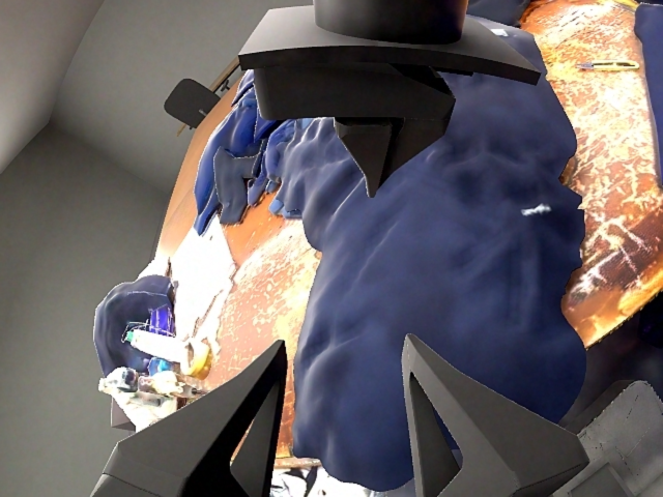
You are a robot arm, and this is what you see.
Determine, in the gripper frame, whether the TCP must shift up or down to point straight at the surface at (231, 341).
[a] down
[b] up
[a] down
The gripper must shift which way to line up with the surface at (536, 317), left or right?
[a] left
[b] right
[b] right
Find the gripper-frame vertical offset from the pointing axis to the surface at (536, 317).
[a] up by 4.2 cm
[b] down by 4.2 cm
[b] down by 4.2 cm
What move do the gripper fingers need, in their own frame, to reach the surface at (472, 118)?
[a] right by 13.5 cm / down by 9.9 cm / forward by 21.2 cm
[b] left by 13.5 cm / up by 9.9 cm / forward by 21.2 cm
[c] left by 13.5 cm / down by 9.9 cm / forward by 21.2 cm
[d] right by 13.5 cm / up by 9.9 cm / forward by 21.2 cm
[d] right by 13.5 cm / up by 9.9 cm / forward by 21.2 cm
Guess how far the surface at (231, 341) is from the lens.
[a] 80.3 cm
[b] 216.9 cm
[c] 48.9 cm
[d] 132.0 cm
[c] 48.9 cm
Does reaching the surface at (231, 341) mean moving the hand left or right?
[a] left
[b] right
[a] left
